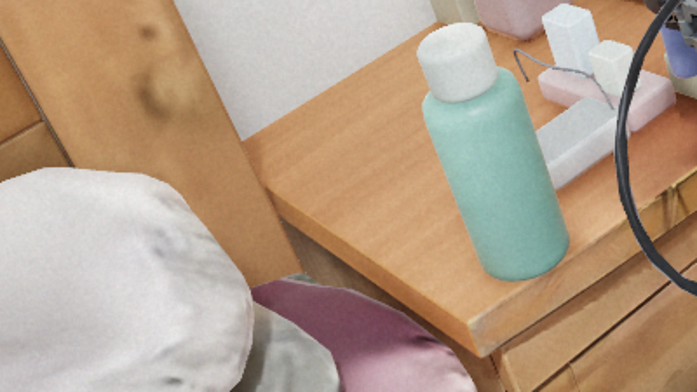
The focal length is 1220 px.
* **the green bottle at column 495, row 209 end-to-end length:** 17.4 centimetres.
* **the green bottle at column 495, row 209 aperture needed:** 6.1 centimetres.
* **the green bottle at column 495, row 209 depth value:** 76.1 centimetres.
